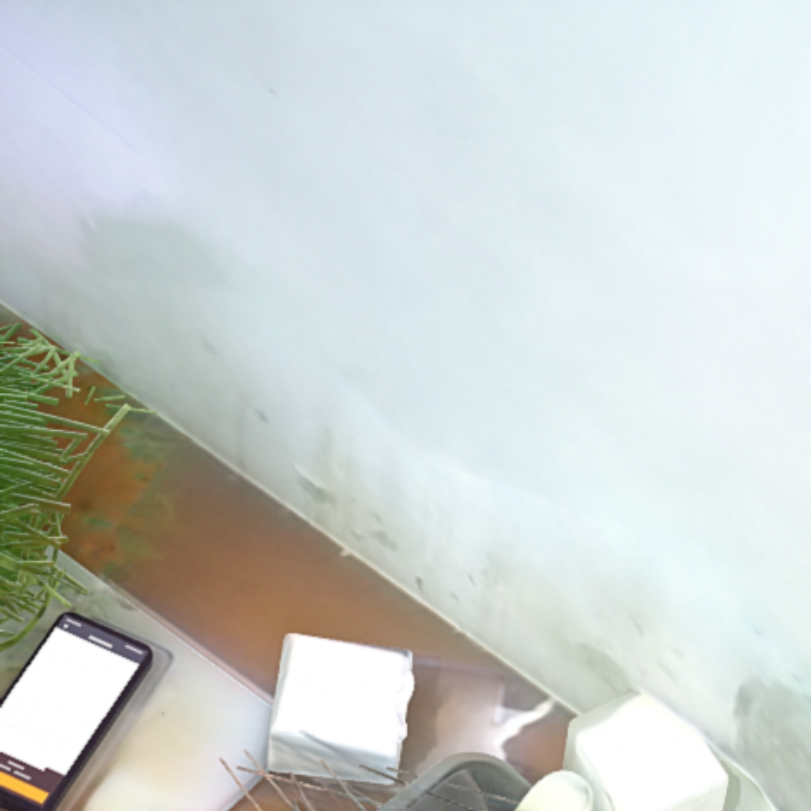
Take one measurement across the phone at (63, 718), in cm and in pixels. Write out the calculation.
Real span ≈ 7.9 cm
Opposite edges: (10, 683), (100, 743)
Span in pixels = sqrt((100 - 10)^2 + (743 - 683)^2) = 108 px
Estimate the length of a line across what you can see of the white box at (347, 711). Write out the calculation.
Real span ≈ 9.3 cm
Opposite edges: (274, 701), (405, 719)
Span in pixels = sqrt((405 - 274)^2 + (719 - 701)^2) = 132 px
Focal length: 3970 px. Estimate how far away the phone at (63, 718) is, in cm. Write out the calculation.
Depth = focal length * real span / span in pixels = 3970 * 7.9 / 108 = 290.4 cm
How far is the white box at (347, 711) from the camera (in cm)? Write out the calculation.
Depth = focal length * real span / span in pixels = 3970 * 9.3 / 132 = 279.7 cm
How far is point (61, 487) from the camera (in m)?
2.881
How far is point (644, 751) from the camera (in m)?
2.802
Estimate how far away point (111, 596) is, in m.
2.903
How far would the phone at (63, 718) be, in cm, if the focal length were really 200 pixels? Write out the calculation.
Depth = focal length * real span / span in pixels = 200 * 7.9 / 108 = 14.6 cm
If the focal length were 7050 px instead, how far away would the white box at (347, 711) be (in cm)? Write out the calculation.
Depth = focal length * real span / span in pixels = 7050 * 9.3 / 132 = 496.7 cm
